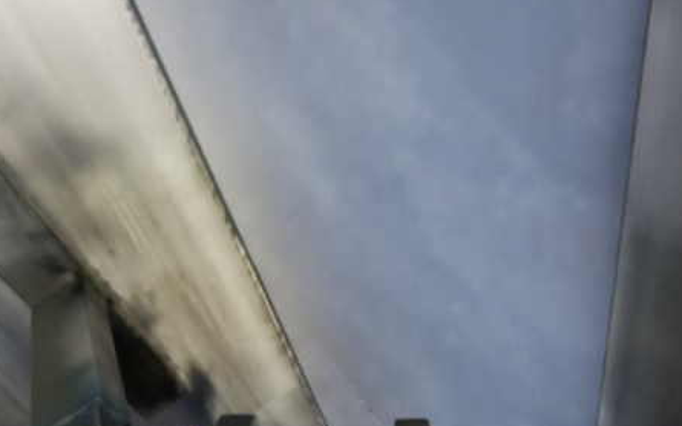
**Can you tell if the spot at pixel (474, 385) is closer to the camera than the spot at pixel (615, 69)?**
no

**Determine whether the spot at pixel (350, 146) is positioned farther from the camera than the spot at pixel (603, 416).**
yes

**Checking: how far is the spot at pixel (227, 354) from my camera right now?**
Estimated at 1.11 metres.

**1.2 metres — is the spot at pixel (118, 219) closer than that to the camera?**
yes

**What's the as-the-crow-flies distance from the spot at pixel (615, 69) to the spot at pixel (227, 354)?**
I'd say 1.11 metres.

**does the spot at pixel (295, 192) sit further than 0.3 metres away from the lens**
yes

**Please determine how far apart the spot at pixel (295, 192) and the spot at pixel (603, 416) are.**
Roughly 0.29 metres in a straight line.

